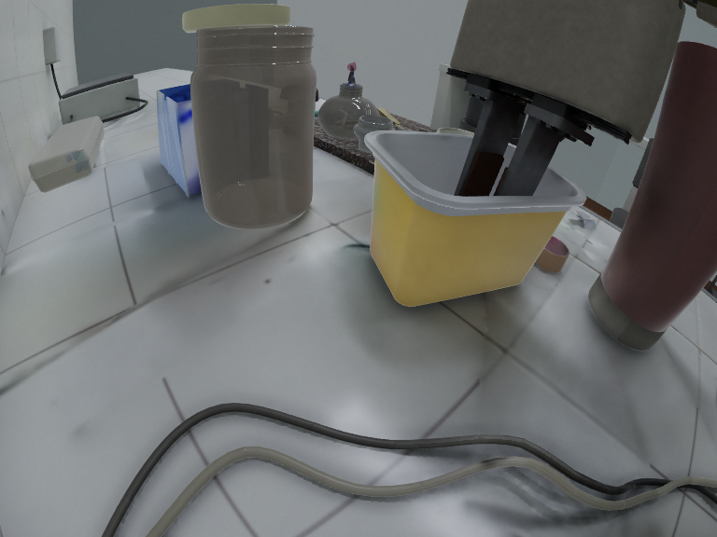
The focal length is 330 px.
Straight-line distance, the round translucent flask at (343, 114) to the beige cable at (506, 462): 0.371 meters.
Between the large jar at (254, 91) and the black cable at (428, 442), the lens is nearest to the black cable.
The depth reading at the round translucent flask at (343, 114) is 0.361 meters.
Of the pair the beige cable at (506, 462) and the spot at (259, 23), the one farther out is the spot at (259, 23).
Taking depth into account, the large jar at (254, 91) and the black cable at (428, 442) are 0.207 meters apart.
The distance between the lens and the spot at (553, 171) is 0.189 meters.
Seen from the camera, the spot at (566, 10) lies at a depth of 0.105 meters.
